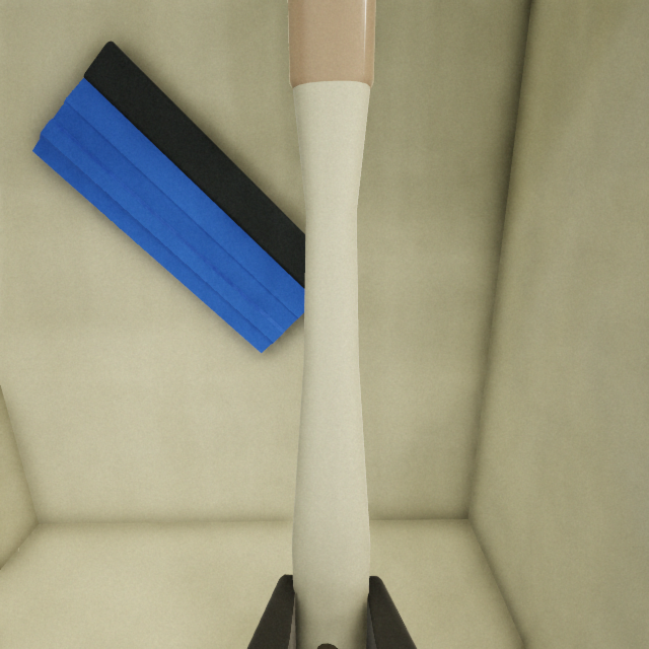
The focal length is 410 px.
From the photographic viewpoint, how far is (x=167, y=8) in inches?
4.84

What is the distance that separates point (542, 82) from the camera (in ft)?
0.386

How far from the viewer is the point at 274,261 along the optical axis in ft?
0.465

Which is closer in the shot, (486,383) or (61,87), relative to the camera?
(61,87)

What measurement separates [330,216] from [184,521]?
0.171m

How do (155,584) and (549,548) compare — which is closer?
(549,548)

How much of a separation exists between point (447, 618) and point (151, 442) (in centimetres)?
12.7

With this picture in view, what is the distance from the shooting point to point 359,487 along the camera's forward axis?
0.070 metres

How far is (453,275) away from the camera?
0.487ft

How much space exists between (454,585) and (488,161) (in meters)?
0.151

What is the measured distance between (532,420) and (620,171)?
0.072 metres

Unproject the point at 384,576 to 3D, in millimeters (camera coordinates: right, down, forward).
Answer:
(23, 95, 156)

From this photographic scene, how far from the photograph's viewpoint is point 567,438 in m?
0.107

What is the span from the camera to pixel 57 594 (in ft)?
0.491

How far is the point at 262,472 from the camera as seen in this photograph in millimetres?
174

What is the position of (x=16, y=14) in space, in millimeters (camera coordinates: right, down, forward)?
(-92, -92, 123)

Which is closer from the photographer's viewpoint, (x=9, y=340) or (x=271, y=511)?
(x=9, y=340)
